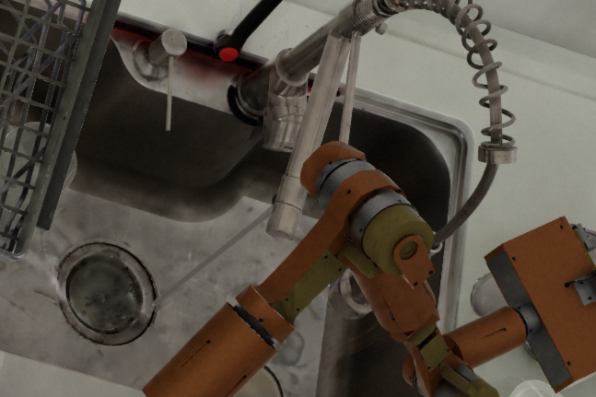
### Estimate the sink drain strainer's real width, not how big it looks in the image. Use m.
0.12 m

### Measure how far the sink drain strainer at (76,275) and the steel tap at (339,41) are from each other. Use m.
0.49 m

